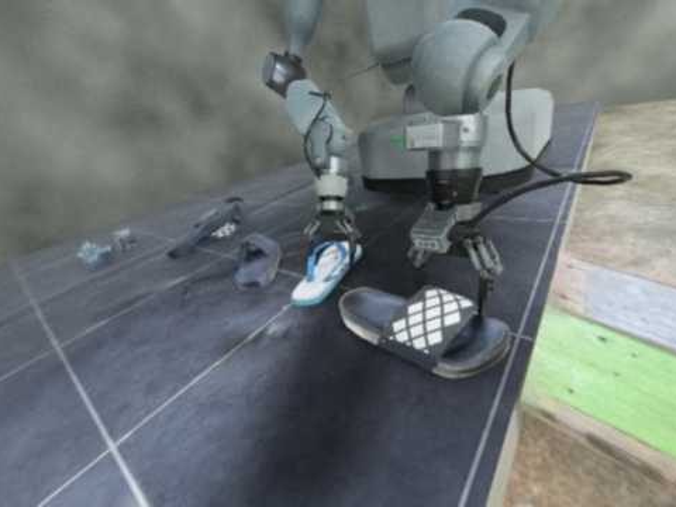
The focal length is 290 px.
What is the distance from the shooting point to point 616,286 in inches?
17.81

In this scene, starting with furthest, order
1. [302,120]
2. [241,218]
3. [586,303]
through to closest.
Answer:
[241,218]
[302,120]
[586,303]

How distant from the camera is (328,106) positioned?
2.314 feet

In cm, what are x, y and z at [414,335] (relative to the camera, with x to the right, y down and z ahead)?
(10.7, 11.3, 38.9)

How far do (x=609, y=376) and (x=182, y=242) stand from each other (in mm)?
1102

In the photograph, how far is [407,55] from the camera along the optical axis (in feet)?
2.40

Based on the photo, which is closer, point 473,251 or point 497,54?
point 497,54

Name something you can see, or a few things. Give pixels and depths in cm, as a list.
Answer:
- plain grey slide sandal (251, 262): 81.1 cm
- black patterned slide sandal (423, 337): 38.0 cm
- grey carburetor (88, 249): 112.3 cm

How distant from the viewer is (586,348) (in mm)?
369

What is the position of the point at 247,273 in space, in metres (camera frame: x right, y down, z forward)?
(-0.218, 0.052, 0.755)

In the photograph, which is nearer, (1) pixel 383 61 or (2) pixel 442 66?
(2) pixel 442 66

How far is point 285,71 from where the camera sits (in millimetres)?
817

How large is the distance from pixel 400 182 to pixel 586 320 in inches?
24.98

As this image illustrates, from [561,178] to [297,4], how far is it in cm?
87.2

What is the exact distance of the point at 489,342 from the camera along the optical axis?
37.1cm

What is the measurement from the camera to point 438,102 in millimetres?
312

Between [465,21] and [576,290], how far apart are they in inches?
17.27

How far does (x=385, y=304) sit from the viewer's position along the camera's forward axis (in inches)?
19.46
